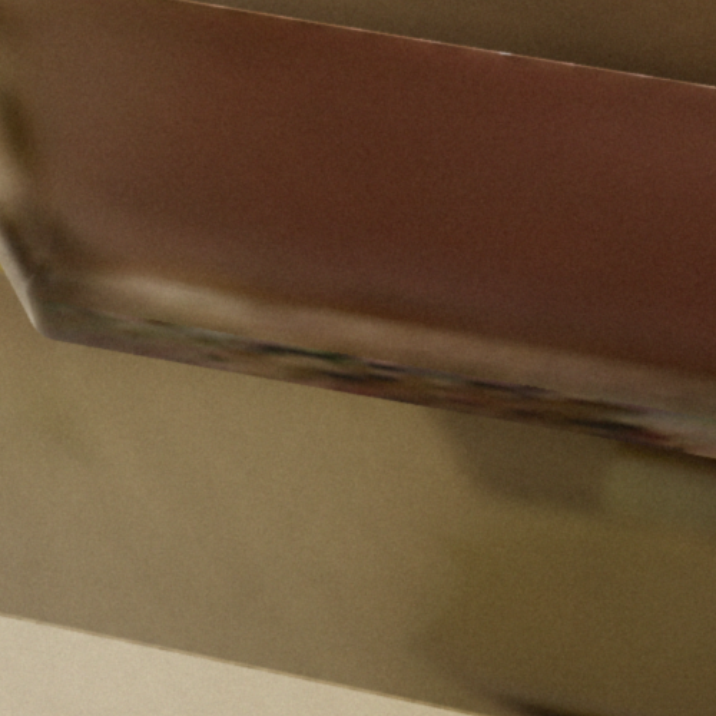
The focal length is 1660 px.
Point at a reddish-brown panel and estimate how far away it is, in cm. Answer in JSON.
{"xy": [295, 165], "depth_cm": 10.1}
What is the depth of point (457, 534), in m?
0.16
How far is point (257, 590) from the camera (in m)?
0.16
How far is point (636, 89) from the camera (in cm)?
10.4
